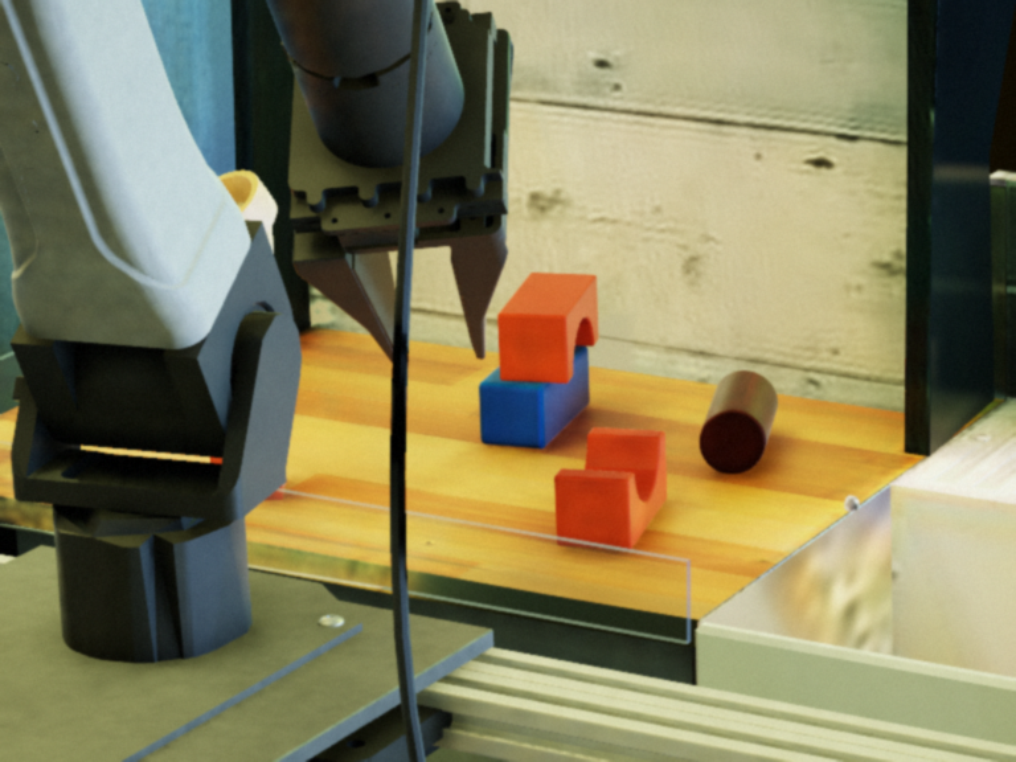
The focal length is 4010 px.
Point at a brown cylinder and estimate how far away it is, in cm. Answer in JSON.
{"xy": [745, 397], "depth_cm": 166.4}
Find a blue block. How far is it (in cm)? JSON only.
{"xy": [519, 401], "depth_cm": 168.8}
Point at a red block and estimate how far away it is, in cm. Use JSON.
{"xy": [543, 298], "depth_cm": 170.0}
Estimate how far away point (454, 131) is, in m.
1.481
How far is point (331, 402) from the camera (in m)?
1.766
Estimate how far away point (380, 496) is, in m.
1.649
